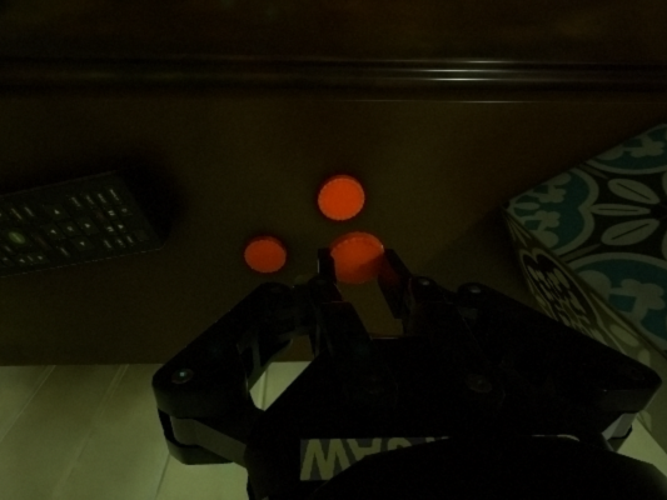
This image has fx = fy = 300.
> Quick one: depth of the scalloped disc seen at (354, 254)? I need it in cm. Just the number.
16.2
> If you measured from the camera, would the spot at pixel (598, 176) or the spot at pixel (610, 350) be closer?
spot at pixel (610, 350)
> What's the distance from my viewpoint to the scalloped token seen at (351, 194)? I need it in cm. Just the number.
20.5
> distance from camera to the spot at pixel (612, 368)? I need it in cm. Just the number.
8.8
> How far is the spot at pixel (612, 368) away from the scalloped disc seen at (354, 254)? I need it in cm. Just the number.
10.4
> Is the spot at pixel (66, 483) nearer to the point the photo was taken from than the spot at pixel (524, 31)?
Nope
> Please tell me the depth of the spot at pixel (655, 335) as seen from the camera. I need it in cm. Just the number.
13.1
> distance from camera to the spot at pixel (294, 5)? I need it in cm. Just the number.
16.9
